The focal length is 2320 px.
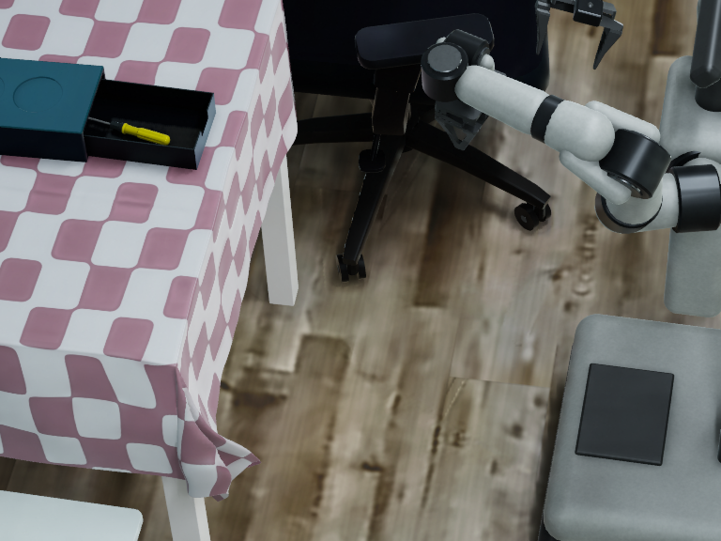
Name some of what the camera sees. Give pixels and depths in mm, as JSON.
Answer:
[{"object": "yellow handled screwdriver", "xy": [127, 128], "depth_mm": 3716}]

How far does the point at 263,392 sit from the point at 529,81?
764 millimetres

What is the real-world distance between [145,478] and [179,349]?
833 millimetres

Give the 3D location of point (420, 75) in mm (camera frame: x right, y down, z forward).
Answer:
(108, -353, 4207)

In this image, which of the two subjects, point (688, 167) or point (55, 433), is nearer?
point (688, 167)

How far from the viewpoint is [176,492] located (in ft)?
12.190

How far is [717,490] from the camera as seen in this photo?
3909 mm

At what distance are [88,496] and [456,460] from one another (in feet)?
2.202

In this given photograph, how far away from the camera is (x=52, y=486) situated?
422.2cm

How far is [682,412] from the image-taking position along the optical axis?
13.182 ft

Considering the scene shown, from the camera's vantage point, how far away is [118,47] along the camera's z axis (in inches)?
152.24

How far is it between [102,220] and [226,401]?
0.800m

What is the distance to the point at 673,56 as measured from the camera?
488.3 centimetres

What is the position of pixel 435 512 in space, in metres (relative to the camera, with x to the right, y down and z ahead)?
(0.134, 0.433, 4.151)

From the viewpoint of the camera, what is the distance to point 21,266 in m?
3.564

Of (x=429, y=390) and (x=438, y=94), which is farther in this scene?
(x=429, y=390)

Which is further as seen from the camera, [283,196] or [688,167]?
[283,196]

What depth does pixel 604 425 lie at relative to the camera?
3.997m
